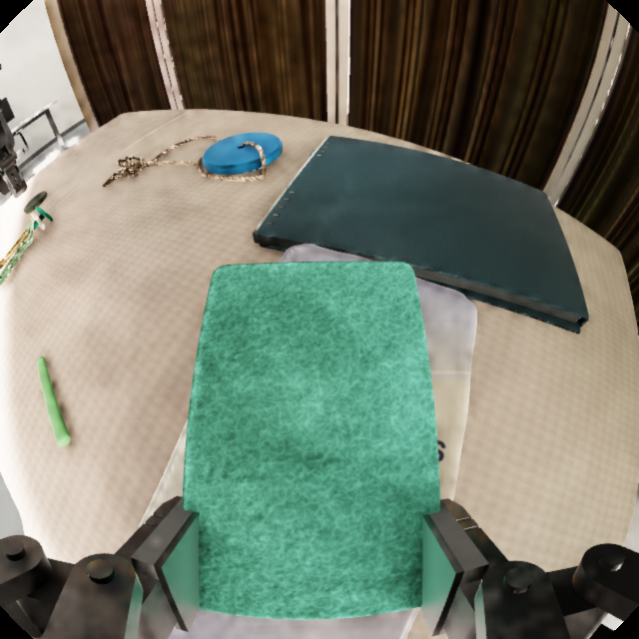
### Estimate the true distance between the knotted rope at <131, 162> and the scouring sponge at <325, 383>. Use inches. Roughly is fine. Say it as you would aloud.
Eighteen inches

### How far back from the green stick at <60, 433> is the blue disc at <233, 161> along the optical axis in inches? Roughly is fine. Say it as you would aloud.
Six inches

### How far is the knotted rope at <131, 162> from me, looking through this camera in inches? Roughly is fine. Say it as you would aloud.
Thirteen inches

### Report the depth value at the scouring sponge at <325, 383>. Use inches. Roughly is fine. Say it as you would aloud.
Three inches

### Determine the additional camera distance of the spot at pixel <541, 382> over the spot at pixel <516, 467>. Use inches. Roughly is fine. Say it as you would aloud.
One inch

